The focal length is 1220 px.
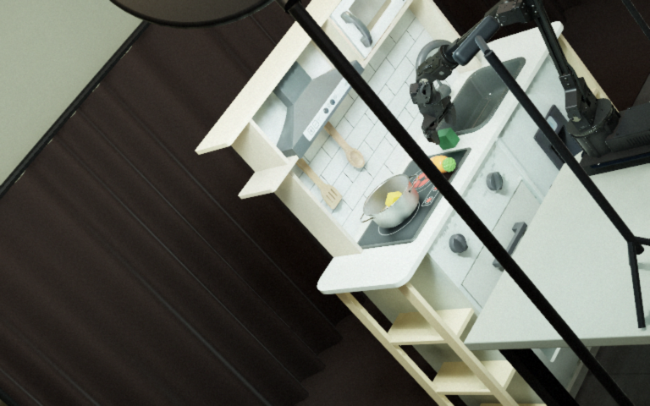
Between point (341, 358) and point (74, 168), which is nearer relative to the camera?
point (74, 168)

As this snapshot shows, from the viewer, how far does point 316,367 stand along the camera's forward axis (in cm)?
346.7

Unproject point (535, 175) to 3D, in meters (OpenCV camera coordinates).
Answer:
(0.457, -0.060, 2.662)

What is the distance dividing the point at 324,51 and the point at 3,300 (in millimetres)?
1678

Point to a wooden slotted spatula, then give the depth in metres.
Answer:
[332,194], 2.615 metres

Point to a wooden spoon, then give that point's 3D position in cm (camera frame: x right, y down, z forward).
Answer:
(354, 156), at (6.4, -10.1, 267.0)

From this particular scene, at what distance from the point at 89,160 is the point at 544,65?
118.9 cm

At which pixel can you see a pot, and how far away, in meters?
(378, 206), 2.629 meters

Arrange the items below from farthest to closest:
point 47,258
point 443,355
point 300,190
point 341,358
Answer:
point 341,358 → point 47,258 → point 443,355 → point 300,190

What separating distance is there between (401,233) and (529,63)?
0.518 meters

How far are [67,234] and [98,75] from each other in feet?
1.416

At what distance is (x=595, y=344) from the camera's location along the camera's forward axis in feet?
6.815

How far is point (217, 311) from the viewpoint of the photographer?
327.7cm

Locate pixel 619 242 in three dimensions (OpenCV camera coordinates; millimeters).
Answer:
(532, 71, 2215)

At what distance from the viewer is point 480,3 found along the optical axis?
396.5 cm

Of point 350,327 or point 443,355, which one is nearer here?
point 443,355

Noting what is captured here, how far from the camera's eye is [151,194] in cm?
320.1

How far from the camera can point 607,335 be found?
6.706 feet

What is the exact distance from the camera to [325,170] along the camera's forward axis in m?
2.641

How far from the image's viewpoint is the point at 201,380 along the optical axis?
10.649ft
